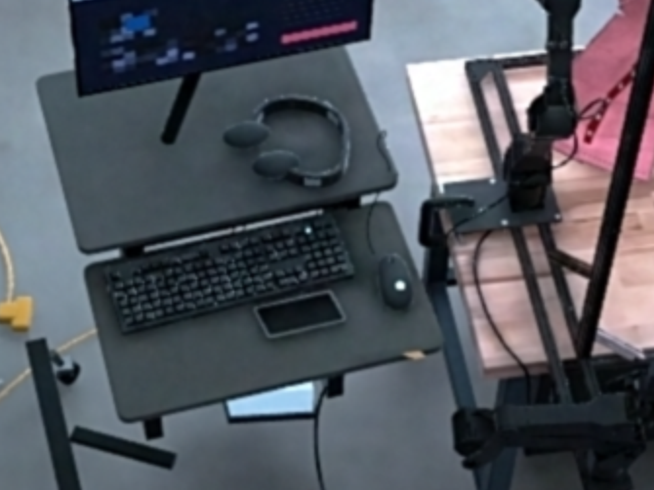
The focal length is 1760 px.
Input: Estimate depth: the headphones at pixel (243, 135). Use cm. Round it. Answer in a sentence.
Output: The headphones at pixel (243, 135) lies at roughly 328 centimetres from the camera.
Input: Estimate depth: the keyboard at pixel (168, 285). Use cm. Round it. Answer in a sentence.
Output: The keyboard at pixel (168, 285) lies at roughly 319 centimetres from the camera.
Input: Estimate depth: the point at (57, 408). Use cm. Round it. Answer in a sentence.
Output: The point at (57, 408) lies at roughly 394 centimetres from the camera.
Input: Estimate depth: the mouse at pixel (389, 291). Use cm. Round it. Answer in a sentence.
Output: The mouse at pixel (389, 291) lies at roughly 318 centimetres from the camera.
